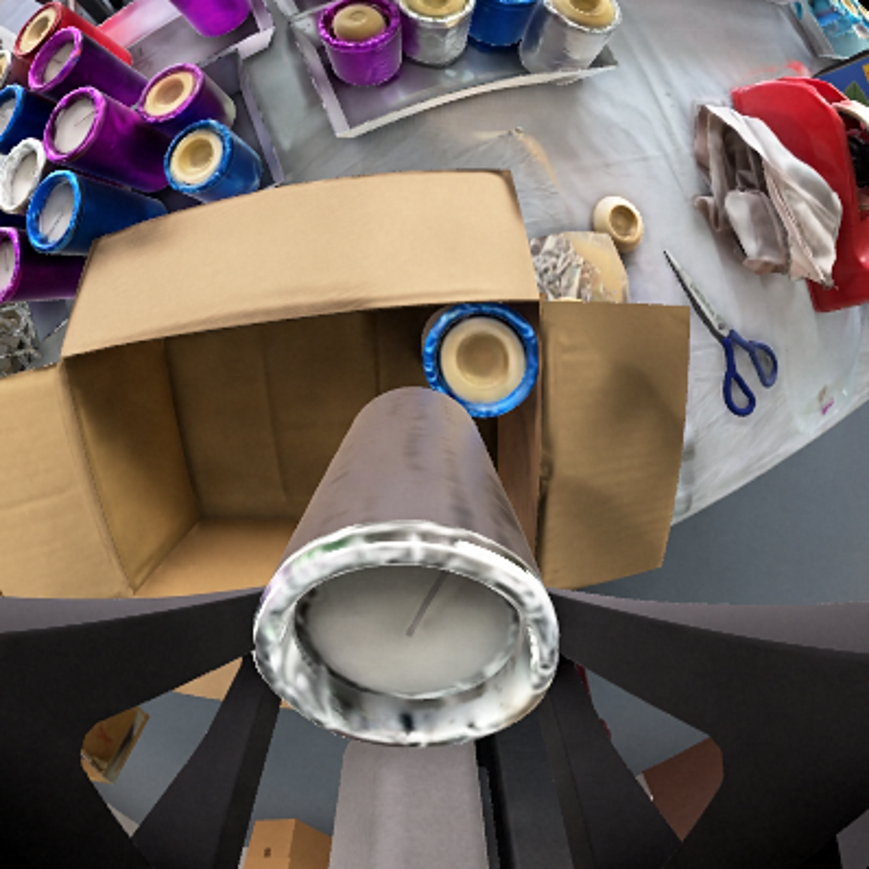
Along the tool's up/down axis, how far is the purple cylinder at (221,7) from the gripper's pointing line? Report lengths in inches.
13.6 up

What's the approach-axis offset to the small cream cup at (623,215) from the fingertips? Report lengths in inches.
8.0

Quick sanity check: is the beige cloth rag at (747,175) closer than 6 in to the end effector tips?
Nope.

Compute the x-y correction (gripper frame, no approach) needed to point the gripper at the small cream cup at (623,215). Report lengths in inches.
6.1 right, 7.0 up

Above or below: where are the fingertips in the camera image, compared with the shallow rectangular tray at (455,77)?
Below.

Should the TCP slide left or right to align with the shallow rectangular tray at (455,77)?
right

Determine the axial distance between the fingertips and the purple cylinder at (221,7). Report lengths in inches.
5.6

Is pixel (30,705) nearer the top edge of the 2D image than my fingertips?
Nope.

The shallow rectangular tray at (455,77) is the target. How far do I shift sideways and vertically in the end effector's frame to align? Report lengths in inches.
1.2 right, 11.0 up

